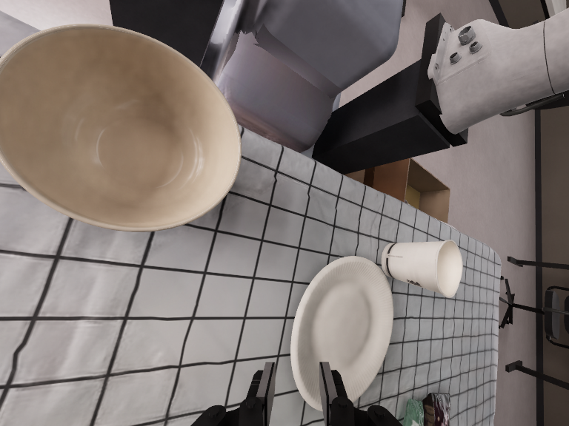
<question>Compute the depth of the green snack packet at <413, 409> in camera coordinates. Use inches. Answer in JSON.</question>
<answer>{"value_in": 13}</answer>
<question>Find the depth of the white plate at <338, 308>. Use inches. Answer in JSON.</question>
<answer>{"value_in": 11}</answer>
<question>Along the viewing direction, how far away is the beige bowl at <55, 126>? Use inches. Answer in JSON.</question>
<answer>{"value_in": 6}</answer>
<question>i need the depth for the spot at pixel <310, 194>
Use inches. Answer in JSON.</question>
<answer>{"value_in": 10}</answer>
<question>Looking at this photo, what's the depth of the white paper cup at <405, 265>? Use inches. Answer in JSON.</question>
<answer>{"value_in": 11}</answer>
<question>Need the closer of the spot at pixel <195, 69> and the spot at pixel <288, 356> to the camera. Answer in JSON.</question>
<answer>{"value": "spot at pixel <195, 69>"}</answer>
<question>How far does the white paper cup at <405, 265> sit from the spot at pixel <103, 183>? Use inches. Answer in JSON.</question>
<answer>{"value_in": 13}</answer>
